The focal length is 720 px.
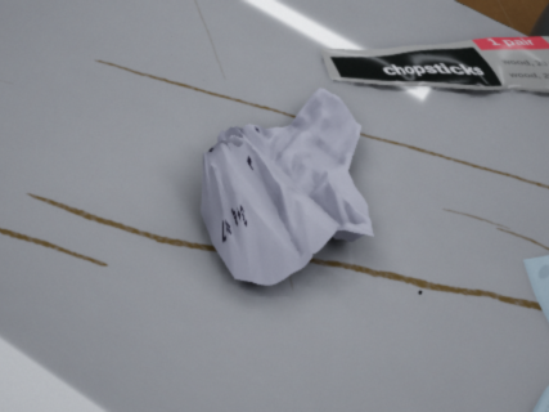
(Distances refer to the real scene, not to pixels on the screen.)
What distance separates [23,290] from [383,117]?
11.02 inches

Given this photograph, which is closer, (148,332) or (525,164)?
(148,332)

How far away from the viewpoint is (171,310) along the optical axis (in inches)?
17.82

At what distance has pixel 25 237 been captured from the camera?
464 mm

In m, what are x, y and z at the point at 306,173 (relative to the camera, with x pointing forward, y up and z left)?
(0.490, 0.022, -0.022)

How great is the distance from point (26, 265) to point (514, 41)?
0.41m

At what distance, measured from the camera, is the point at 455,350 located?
46.1 cm

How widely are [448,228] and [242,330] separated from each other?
0.16m

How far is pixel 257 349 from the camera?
0.45 metres

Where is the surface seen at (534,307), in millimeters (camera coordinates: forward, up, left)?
(481, -67, -173)

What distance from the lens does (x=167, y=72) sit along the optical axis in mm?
534

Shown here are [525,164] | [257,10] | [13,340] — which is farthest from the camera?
[257,10]

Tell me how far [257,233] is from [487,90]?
0.767 feet

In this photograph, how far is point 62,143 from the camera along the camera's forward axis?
1.632 ft

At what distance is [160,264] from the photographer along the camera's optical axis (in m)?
0.47

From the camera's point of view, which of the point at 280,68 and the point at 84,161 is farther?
the point at 280,68

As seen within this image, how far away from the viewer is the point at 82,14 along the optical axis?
1.802ft
